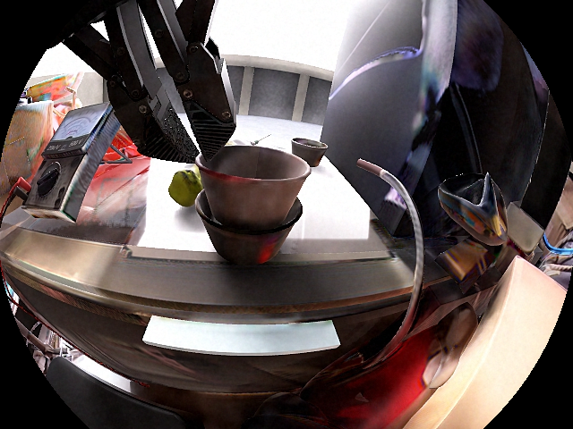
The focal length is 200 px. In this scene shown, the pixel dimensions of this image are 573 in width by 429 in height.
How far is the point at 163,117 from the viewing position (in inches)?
3.74

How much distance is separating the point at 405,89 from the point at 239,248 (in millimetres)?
278

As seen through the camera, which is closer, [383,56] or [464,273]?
[464,273]

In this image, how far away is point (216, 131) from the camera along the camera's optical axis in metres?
0.108

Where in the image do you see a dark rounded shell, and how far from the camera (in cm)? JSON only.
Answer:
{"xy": [462, 203], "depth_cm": 13.6}

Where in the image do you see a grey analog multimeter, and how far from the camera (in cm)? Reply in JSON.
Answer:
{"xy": [70, 147], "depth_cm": 13.1}

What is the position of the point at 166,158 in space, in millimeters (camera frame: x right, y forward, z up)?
(-84, 119, 39)

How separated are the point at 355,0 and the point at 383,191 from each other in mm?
506

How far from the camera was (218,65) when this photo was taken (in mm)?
81

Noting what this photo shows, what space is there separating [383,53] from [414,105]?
0.456ft

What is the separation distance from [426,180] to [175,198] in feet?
0.961

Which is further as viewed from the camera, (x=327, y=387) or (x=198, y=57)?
(x=327, y=387)

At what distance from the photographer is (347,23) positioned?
333 millimetres

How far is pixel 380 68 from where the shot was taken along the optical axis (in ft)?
0.800

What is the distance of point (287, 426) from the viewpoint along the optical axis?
0.561ft

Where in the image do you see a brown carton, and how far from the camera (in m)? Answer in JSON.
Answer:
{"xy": [461, 263], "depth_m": 0.173}

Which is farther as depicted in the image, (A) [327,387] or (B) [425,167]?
(A) [327,387]

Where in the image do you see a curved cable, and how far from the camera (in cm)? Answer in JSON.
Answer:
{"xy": [397, 340], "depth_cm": 16.0}

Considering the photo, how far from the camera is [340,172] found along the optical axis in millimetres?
409

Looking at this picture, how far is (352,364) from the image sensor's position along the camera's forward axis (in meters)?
0.250

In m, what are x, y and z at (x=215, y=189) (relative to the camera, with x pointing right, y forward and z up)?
(-0.045, 0.122, 0.016)
